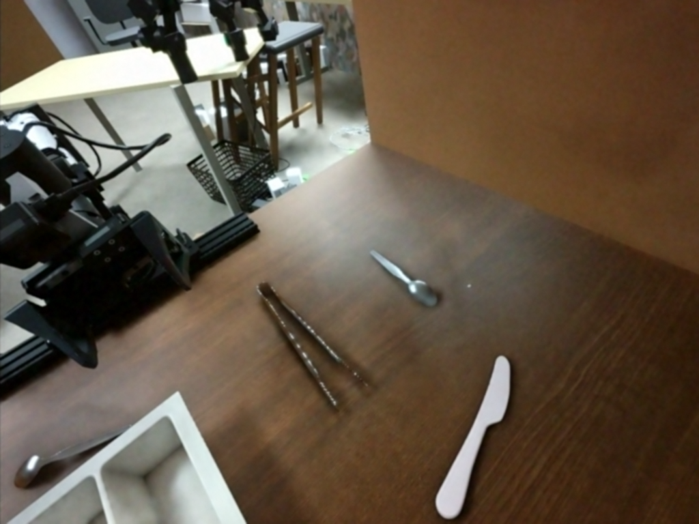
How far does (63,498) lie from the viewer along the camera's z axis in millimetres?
315

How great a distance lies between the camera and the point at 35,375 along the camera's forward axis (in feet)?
1.556

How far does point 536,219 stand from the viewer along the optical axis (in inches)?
20.83

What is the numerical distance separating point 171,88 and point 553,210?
1514 millimetres

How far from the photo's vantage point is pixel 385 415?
0.367 metres

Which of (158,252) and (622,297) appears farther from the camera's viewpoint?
(622,297)

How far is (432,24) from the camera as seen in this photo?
19.40 inches

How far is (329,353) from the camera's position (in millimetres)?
428

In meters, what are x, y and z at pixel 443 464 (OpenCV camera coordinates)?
(0.093, 0.202, 0.329)

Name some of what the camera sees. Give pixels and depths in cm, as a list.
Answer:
- plastic knife (497,385): 36.4 cm
- silver teaspoon (20,480): 36.9 cm
- silver utensil (420,290): 45.2 cm

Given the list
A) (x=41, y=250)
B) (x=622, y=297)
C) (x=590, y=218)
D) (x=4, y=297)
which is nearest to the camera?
(x=41, y=250)

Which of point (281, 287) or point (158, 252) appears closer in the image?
point (158, 252)

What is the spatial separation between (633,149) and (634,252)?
14.8 centimetres

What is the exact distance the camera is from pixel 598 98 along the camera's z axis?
1.291 feet

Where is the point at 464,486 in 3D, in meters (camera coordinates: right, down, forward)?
(0.107, 0.210, 0.308)

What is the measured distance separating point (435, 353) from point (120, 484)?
361 mm

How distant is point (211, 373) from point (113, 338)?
0.189 metres

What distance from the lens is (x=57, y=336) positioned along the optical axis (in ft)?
0.897
